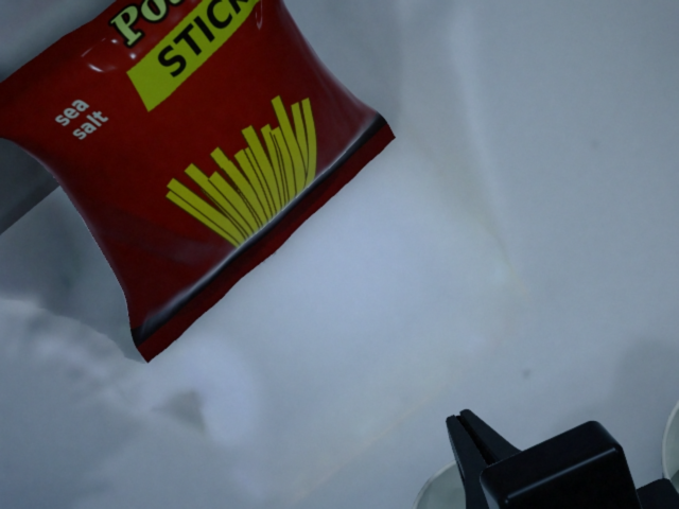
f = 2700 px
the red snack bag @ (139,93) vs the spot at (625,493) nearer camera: spot at (625,493)
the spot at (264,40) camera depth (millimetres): 1055
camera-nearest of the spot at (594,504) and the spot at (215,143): spot at (594,504)
